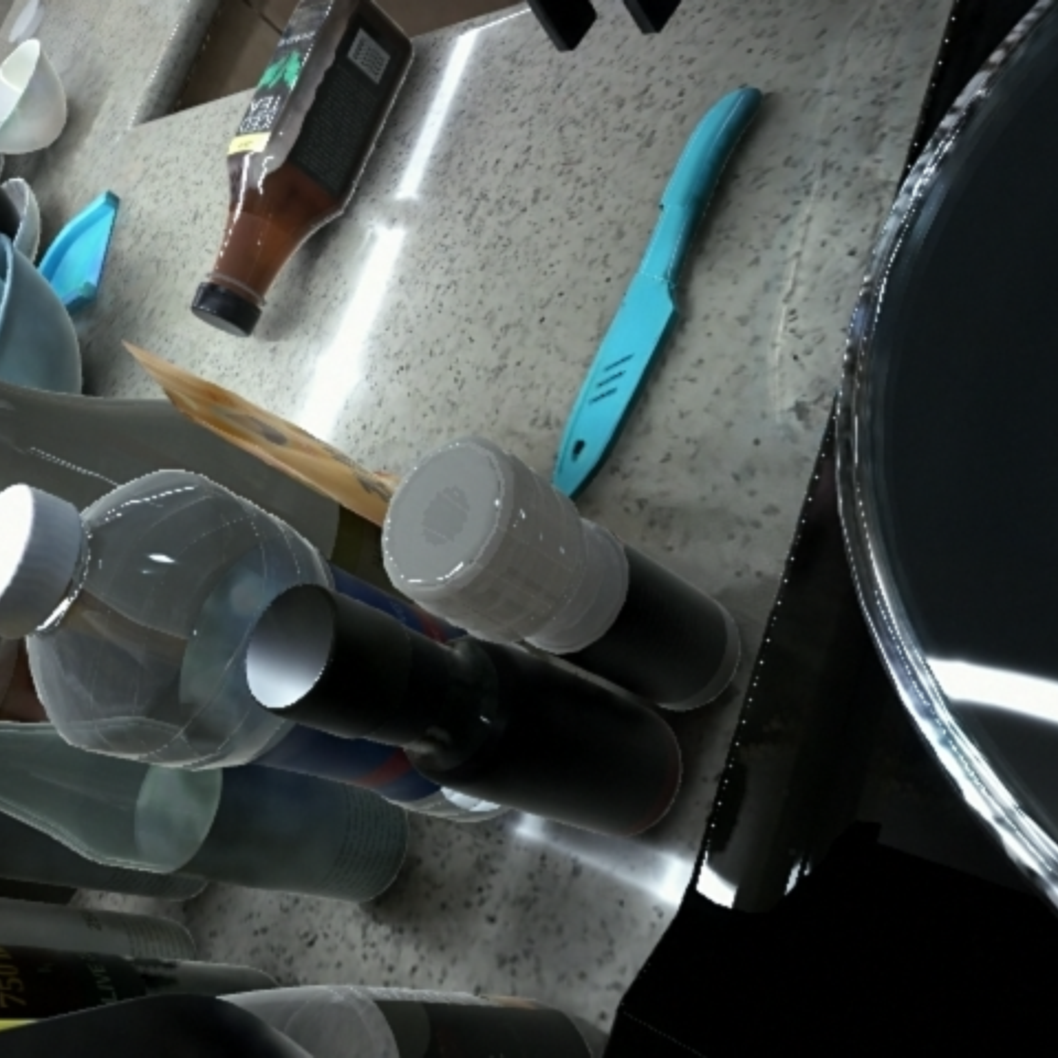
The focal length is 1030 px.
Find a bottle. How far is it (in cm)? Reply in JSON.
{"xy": [318, 109], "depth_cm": 61.4}
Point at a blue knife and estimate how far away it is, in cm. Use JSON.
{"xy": [666, 236], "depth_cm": 44.5}
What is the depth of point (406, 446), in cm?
52.3
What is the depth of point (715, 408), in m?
0.408
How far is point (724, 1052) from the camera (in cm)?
24.4
